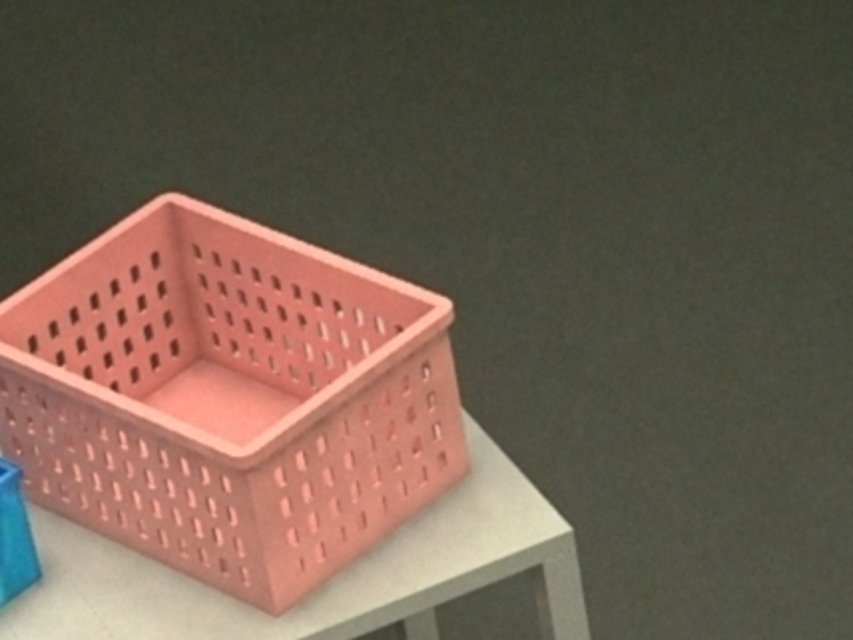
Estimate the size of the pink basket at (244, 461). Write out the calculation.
Actual size ≈ 39.4 cm
Edges: (13, 295), (442, 496)
Size in pixels = sqrt((442 - 13)^2 + (496 - 295)^2) = 474 px
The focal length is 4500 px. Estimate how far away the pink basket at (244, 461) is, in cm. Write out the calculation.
Distance from the camera = focal length * actual size / size in pixels = 4500 * 39.4 / 474 = 374.1 cm
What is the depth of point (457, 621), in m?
4.810
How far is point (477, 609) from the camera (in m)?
4.820
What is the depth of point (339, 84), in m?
5.731
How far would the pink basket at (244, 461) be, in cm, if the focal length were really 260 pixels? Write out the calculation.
Distance from the camera = focal length * actual size / size in pixels = 260 * 39.4 / 474 = 21.6 cm
